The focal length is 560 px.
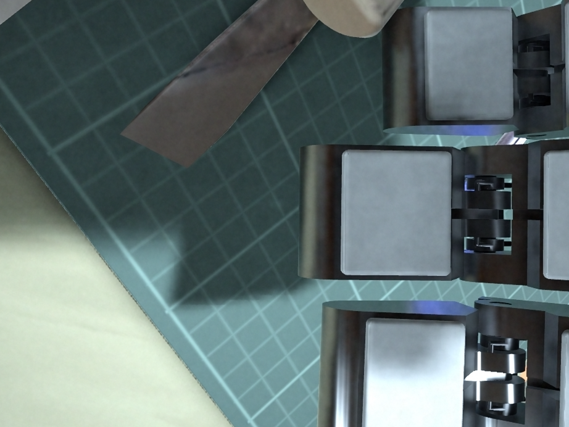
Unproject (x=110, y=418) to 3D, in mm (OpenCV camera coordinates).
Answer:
(-57, 67, 184)

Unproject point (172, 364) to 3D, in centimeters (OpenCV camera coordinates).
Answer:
(-3.8, 5.1, 19.2)

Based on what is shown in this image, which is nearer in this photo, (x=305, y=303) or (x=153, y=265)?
(x=153, y=265)

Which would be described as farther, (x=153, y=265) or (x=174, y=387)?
(x=174, y=387)

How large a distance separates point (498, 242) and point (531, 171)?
0.060 feet

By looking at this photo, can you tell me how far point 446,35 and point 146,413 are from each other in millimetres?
152

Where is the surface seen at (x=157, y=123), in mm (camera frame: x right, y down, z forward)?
(-36, -26, 158)

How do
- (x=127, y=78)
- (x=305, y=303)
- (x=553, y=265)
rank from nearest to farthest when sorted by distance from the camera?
(x=553, y=265) < (x=127, y=78) < (x=305, y=303)

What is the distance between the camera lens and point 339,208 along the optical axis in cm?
11.8

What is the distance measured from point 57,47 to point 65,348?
88mm

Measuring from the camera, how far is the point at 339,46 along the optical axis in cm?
18.4

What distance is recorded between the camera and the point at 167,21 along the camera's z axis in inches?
5.99

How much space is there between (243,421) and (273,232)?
0.240 feet

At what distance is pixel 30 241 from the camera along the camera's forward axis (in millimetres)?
155

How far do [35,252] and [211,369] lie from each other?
72 millimetres

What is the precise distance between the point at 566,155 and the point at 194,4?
10.3 centimetres

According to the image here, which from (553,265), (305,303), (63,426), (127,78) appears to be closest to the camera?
(553,265)

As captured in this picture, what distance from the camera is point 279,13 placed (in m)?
0.164

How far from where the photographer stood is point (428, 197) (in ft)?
0.381

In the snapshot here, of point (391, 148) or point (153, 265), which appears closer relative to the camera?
point (391, 148)

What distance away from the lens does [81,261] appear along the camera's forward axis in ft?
0.539

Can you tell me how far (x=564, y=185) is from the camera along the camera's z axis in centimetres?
11.1

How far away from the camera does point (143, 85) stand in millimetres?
153
